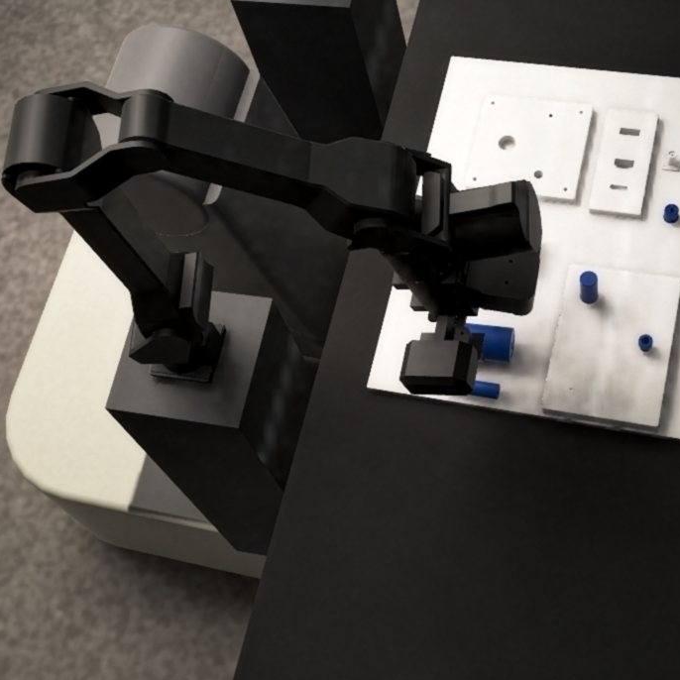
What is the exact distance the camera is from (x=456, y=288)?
3.616 ft

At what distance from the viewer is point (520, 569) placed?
1174mm

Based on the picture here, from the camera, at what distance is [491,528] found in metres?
1.194

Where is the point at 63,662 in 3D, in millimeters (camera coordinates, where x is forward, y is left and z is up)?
(2068, 427, -499)

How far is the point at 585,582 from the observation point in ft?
3.802

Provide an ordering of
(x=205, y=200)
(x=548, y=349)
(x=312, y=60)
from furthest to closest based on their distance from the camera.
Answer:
(x=312, y=60) > (x=205, y=200) > (x=548, y=349)

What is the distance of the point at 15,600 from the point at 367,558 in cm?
109.1

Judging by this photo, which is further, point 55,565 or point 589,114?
point 55,565

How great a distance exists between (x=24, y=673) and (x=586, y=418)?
120.6 centimetres

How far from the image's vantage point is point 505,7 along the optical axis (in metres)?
1.429

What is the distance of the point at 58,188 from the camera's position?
0.964 m

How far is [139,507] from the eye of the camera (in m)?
1.833

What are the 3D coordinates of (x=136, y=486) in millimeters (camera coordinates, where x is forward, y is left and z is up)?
(1846, 281, -202)

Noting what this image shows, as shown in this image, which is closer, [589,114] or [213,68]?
[589,114]

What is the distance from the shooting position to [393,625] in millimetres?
1174

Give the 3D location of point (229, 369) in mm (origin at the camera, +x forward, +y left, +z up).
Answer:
(1311, 108, -29)

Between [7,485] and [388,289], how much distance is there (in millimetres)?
1119

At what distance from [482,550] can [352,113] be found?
681mm

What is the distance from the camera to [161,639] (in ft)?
6.741

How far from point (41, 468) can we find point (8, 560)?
0.342 metres

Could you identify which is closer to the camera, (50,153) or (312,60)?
(50,153)

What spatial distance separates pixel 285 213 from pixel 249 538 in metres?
0.421

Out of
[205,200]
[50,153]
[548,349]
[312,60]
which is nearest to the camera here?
[50,153]
